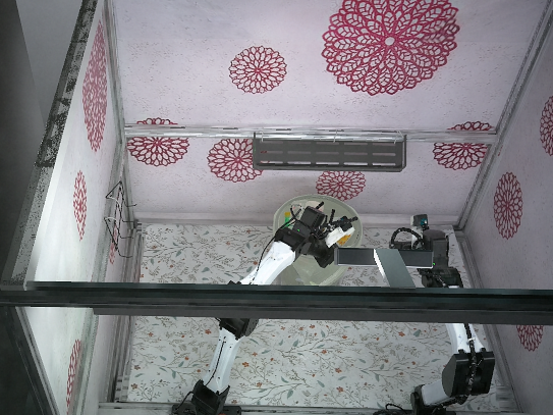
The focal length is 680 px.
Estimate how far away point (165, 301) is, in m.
1.05
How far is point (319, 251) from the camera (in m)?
1.89
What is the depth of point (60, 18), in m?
3.15
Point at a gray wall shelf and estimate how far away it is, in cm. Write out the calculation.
Position in the image: (341, 157)
Edge pixels: (252, 150), (406, 153)
Size in the image = sqrt((406 - 252)^2 + (153 - 150)^2) = 154 px
Physical size: about 48.9 cm
Distance from the camera = focal length * physical size / size in the image = 680 * 48.9 / 154 = 215.9 cm
